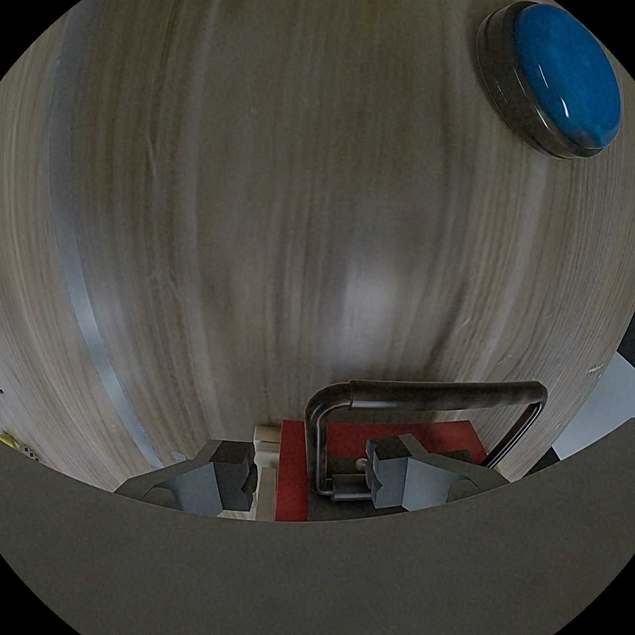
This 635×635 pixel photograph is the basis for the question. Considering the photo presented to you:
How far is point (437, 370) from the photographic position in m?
0.15

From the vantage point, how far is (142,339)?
0.452 feet

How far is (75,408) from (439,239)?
31.2cm

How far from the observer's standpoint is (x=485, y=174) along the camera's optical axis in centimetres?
10.0

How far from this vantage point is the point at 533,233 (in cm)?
11.3

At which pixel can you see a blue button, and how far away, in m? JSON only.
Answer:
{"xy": [540, 122], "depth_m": 0.065}

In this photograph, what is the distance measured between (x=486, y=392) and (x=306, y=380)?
10.1 cm

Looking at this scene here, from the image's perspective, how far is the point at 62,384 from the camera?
0.16 meters

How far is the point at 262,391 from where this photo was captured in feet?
0.52

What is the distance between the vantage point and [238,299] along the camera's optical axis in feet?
0.42

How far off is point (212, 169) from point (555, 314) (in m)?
0.22

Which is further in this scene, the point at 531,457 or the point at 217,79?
the point at 531,457

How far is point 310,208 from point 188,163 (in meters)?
0.06

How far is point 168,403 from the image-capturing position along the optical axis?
163 mm

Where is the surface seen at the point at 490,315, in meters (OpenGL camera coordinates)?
(0.101, 0.001, -0.137)

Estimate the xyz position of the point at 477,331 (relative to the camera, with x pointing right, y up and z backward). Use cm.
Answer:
(9.5, -0.8, -14.2)

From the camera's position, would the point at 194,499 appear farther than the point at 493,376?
No
